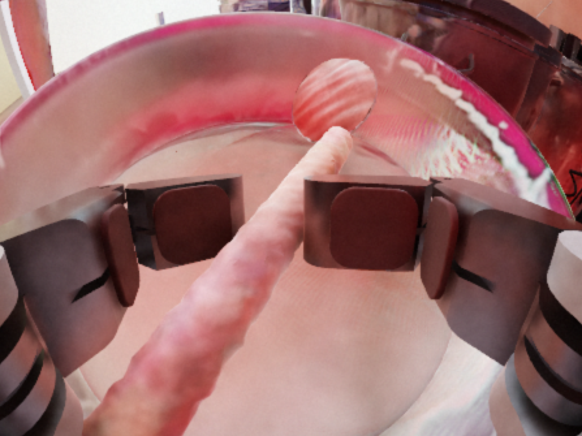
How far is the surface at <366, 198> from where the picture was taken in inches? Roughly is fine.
Relative to the camera, the surface at <366, 198> sits at a depth of 3 in.
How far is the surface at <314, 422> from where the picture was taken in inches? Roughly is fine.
Relative to the camera, the surface at <314, 422> sits at a depth of 5 in.
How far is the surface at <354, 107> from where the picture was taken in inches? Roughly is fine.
Relative to the camera, the surface at <354, 107> sits at a depth of 8 in.
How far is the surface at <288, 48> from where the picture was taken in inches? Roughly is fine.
Relative to the camera, the surface at <288, 48> sits at a depth of 12 in.
